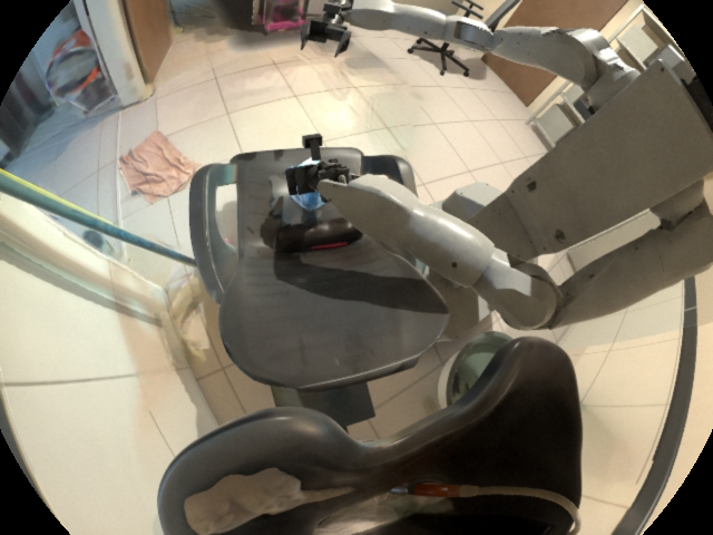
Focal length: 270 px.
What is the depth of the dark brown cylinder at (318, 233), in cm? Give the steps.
Physical size ≈ 7.5 cm
Opposite edges: (317, 221), (320, 249)
Apparent size = sqrt((320 - 317)^2 + (249 - 221)^2) = 28 px
Distance from the camera = focal length * physical size / apparent size = 270 * 7.5 / 28 = 72.3 cm
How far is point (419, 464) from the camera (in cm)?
35.1
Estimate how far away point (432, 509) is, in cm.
40.2
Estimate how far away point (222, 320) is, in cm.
42.7
